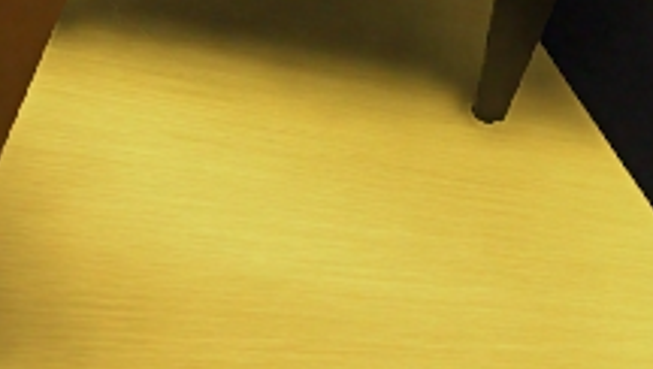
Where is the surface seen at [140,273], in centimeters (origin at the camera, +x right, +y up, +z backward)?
(-6.3, -3.0, -41.6)

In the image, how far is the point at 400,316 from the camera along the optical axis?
0.467 metres

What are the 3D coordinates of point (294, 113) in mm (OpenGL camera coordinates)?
(-14, 31, -538)

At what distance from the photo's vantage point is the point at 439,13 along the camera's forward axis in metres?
0.688

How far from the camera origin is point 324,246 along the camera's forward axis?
18.78 inches

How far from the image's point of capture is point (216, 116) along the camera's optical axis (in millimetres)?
508

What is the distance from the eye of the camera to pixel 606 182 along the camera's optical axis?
2.071ft

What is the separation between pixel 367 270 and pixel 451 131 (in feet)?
0.451

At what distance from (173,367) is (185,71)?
0.556ft

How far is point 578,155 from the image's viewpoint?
0.639 meters

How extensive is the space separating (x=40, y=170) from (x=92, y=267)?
0.046 m

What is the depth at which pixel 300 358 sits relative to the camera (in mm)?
423

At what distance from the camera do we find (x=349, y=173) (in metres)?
0.523

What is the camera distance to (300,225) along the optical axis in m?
0.480

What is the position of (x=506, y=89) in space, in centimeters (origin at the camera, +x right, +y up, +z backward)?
(8.9, 4.7, -60.3)
